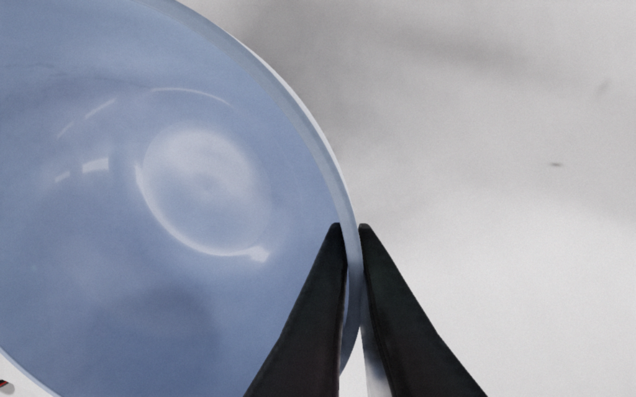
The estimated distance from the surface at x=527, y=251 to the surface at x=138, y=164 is sixteen centimetres.
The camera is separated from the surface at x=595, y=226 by sixteen centimetres.
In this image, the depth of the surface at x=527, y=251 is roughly seventeen centimetres.
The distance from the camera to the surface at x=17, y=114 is thirteen centimetres.
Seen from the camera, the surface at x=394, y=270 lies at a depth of nine centimetres.
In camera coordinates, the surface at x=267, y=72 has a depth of eight centimetres.
